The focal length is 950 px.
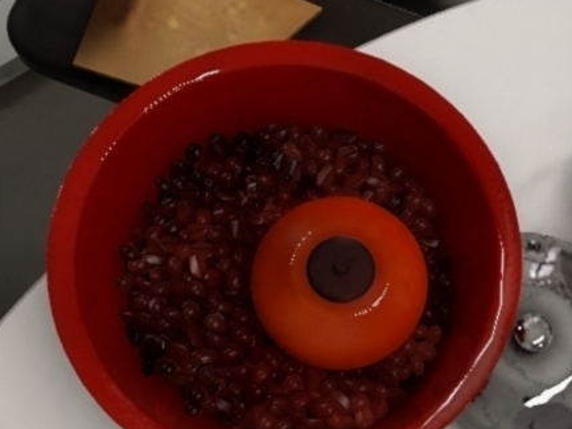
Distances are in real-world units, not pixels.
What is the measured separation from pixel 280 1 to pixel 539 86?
5.85 inches

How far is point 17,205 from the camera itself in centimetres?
120.3

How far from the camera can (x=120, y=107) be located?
35.6cm

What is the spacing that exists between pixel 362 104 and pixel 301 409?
0.118m

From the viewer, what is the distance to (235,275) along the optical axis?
0.359m

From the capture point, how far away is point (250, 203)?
369 millimetres

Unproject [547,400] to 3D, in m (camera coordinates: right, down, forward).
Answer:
(0.101, 0.072, 0.357)

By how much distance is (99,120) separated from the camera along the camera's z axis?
4.066ft

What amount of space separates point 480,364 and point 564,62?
168 millimetres

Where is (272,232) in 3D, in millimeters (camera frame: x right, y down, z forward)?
(-4, 7, 344)

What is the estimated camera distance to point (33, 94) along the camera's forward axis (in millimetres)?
1256

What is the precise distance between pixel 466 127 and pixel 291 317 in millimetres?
95

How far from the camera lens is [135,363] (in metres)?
0.353

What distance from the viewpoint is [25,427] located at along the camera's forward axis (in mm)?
373
